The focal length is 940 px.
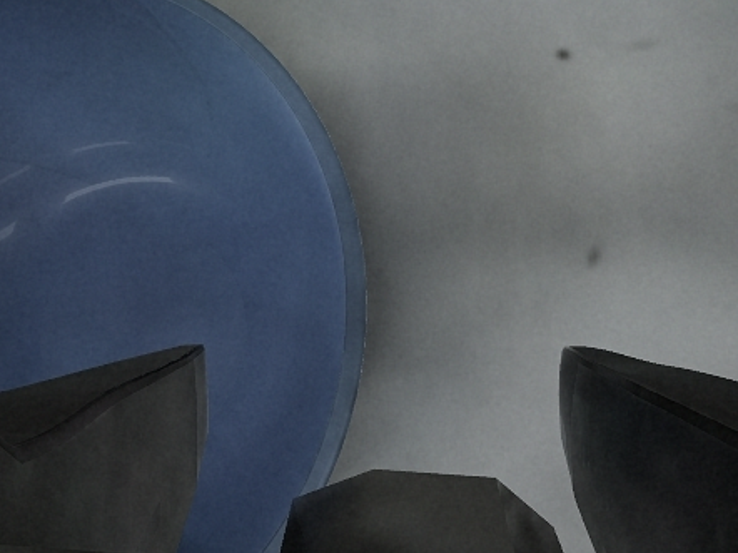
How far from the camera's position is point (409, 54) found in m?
0.22

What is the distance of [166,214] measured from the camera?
0.22 metres

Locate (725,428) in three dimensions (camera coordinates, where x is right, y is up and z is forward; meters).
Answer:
(0.029, -0.012, 0.077)

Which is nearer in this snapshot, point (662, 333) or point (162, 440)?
point (162, 440)

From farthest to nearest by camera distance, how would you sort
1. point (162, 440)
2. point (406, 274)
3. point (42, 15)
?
1. point (406, 274)
2. point (42, 15)
3. point (162, 440)

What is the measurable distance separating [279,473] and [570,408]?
0.09 m

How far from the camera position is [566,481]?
7.85 inches

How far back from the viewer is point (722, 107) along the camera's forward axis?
0.20 meters

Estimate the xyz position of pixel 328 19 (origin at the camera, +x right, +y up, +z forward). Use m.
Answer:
(-0.010, 0.062, 0.227)

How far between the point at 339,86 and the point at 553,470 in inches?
3.96

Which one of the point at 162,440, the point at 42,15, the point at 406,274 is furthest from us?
the point at 406,274

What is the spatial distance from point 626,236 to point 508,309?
0.03 m

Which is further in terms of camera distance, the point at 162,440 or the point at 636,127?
the point at 636,127

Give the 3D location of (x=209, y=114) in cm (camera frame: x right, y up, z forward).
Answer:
(-3.5, 3.6, 20.8)

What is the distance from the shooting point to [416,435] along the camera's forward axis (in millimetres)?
208

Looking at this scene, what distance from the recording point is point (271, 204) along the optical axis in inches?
8.27

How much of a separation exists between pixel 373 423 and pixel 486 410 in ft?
0.08

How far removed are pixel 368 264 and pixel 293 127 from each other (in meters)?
0.05

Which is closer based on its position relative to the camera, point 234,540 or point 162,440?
point 162,440

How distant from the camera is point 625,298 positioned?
0.662 ft

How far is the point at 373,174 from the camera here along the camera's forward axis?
0.719ft

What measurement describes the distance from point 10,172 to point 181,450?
0.453 feet

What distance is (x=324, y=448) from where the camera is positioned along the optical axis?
153mm
